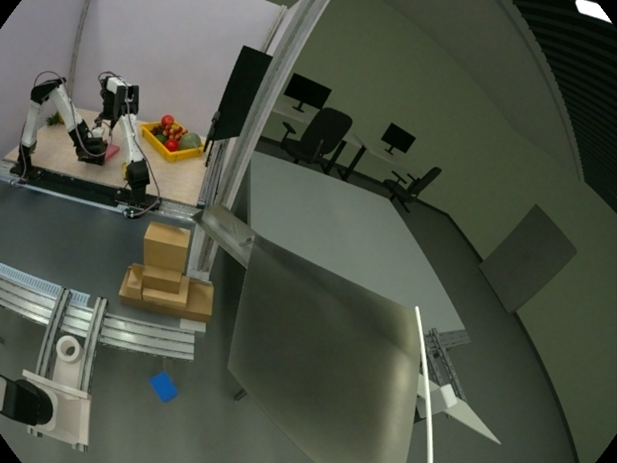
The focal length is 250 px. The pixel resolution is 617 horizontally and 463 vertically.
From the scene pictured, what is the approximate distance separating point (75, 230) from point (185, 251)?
0.511 metres

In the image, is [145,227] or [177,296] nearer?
[177,296]

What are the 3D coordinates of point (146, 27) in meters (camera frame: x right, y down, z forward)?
(-0.921, -1.158, 0.901)

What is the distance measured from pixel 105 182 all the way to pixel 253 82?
0.851 m

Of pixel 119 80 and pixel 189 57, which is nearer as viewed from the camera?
pixel 119 80

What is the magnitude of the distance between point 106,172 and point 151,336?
2.542 ft

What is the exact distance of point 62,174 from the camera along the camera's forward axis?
27.96 inches

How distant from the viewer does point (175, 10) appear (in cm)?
88.8

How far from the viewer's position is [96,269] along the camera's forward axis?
0.572 m

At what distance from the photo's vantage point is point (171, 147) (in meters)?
1.128

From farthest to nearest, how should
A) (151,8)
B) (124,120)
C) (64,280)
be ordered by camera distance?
1. (151,8)
2. (124,120)
3. (64,280)

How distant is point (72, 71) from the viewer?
860mm

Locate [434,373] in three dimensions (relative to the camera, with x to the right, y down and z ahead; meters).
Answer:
(0.522, 0.589, 0.851)

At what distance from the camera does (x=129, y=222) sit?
75.4cm

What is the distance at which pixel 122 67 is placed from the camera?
101.1 centimetres

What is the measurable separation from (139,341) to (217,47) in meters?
1.456

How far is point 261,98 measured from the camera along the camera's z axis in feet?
1.524
